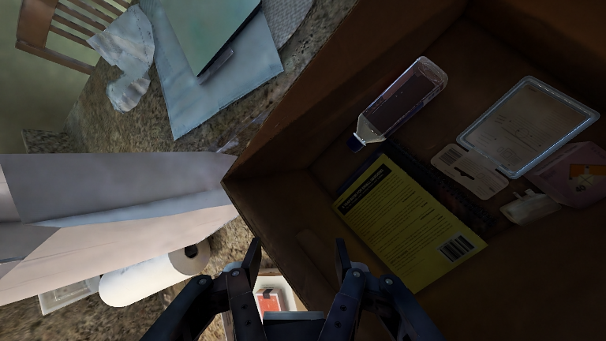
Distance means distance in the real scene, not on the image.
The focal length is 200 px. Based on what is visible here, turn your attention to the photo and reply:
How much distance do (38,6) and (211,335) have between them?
3.802 ft

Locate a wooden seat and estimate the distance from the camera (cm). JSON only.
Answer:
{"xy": [28, 16], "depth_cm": 63.8}

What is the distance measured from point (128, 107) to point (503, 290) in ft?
2.539

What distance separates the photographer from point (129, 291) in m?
0.535

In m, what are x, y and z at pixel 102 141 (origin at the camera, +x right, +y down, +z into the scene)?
(-0.637, -0.091, 0.640)

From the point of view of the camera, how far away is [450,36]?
1.117 feet

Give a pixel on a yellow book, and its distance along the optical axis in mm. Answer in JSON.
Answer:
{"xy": [394, 207], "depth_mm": 350}

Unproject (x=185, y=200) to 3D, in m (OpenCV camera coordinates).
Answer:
(-0.189, 0.048, 0.325)

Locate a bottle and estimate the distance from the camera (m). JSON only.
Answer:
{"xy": [417, 93], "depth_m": 0.313}

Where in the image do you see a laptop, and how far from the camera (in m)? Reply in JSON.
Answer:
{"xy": [196, 31], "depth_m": 0.414}

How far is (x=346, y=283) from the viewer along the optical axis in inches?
4.68

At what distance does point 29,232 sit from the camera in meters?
0.300

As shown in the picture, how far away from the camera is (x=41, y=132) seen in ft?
2.281

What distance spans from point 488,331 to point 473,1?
0.433 meters

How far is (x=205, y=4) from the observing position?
15.78 inches

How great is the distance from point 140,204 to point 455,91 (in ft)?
1.707

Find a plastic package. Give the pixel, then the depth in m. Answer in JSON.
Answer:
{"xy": [535, 117], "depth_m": 0.287}

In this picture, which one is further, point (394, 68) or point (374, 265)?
point (374, 265)

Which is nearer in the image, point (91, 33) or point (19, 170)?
point (19, 170)

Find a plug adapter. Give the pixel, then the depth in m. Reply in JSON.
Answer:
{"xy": [527, 213], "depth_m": 0.279}

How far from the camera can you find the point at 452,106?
1.129 feet

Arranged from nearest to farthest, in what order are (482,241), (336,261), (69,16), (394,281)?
(394,281), (336,261), (482,241), (69,16)

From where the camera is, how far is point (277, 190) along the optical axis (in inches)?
11.86
